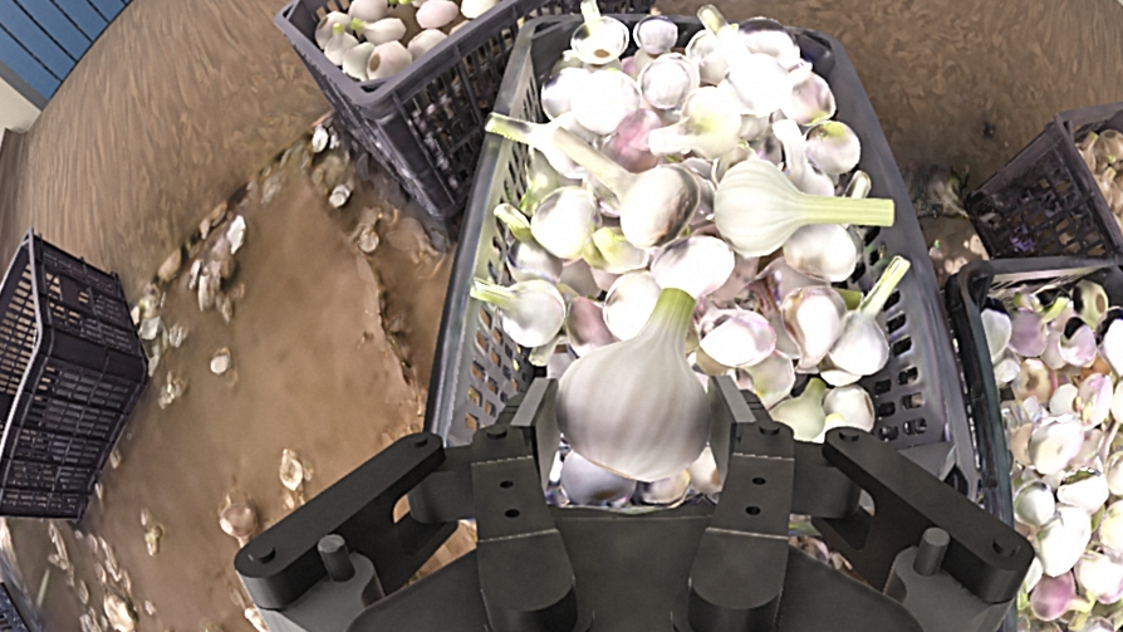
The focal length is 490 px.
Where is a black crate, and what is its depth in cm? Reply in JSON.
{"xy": [1009, 180], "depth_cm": 49.6}
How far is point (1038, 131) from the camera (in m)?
0.651
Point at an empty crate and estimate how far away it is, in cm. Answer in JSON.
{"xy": [113, 376], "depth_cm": 44.6}
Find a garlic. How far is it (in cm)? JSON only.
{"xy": [754, 92], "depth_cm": 30.4}
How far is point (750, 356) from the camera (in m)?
0.260
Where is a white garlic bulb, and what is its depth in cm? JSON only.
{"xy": [636, 401], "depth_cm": 12.4}
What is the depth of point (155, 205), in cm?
61.6
